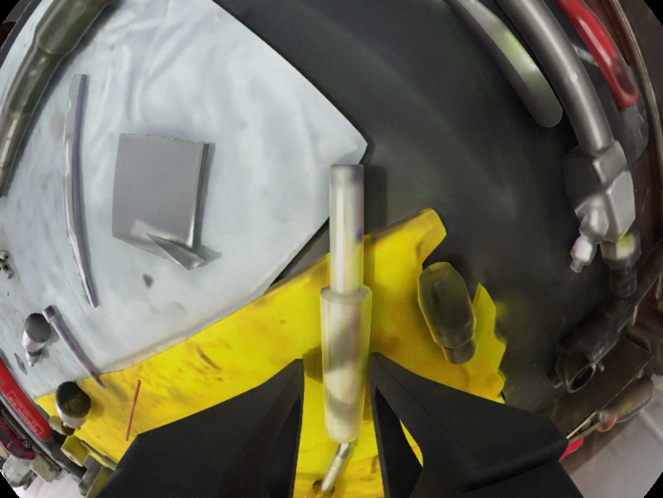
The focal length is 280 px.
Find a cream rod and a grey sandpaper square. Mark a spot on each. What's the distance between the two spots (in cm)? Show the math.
Cream rod: at (351, 359), depth ≈ 8.9 cm
Grey sandpaper square: at (141, 210), depth ≈ 8.2 cm
Offset in the image plane ≈ 9.1 cm
Depth offset = 8.9 - 8.2 = 0.7 cm
Distance = sqrt(offset in the image plane^2 + depth offset^2) = sqrt(9.1^2 + 0.7^2) = 9.1 cm
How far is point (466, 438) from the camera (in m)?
0.031
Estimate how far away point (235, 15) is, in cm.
6.8
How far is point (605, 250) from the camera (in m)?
0.087
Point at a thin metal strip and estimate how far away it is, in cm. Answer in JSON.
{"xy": [74, 216], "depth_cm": 8.0}
